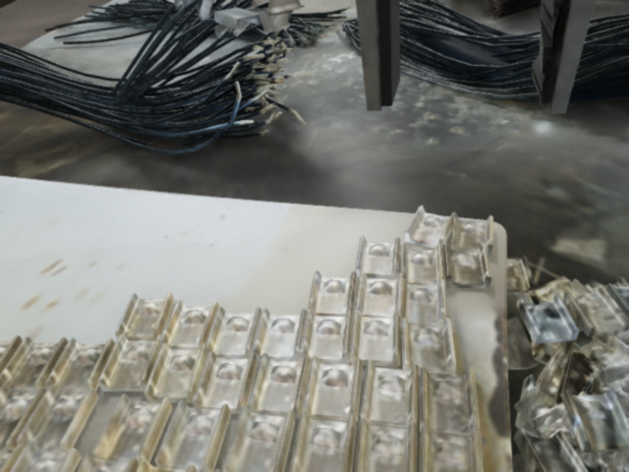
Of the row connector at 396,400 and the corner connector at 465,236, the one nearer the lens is the row connector.
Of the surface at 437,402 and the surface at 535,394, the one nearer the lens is the surface at 437,402.
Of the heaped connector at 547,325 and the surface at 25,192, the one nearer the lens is the heaped connector at 547,325.
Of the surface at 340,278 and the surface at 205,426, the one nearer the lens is the surface at 205,426.
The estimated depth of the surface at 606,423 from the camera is 14cm.
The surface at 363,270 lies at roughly 16cm from the camera.
